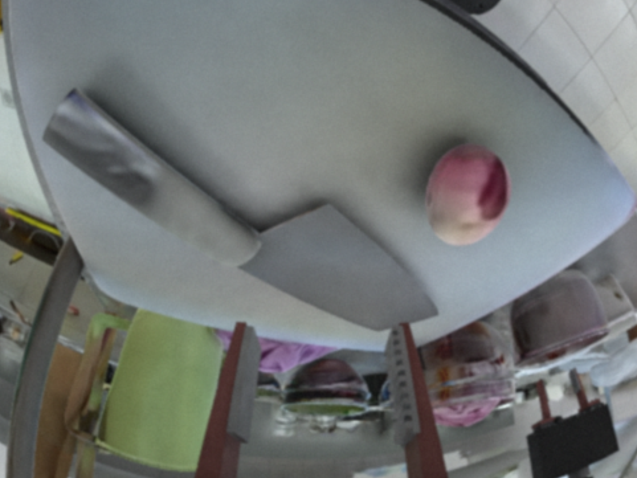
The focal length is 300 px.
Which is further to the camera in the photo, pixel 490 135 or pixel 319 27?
pixel 490 135

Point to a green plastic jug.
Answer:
[168,363]

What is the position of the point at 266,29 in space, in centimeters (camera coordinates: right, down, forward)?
(-1.7, -6.6, 7.9)

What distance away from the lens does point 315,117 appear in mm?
107

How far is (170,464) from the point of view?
0.246m

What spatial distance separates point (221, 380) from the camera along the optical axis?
8.8 cm

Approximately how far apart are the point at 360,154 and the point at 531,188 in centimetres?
9.7

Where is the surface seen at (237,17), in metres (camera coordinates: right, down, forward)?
(-0.026, -0.070, 0.075)

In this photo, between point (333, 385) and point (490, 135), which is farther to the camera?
point (333, 385)

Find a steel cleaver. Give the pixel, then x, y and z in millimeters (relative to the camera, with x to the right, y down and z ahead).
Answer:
(327,258), at (5, 11, 170)

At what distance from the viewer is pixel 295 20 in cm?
7.6

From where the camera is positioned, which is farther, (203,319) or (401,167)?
(203,319)

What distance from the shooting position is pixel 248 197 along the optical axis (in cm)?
14.5

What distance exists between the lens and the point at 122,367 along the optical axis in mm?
296

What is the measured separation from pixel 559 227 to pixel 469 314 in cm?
14.7

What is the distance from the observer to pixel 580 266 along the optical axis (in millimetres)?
251

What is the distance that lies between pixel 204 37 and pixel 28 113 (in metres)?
0.113

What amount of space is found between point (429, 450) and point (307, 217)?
10.7 cm

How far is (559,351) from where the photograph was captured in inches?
11.39
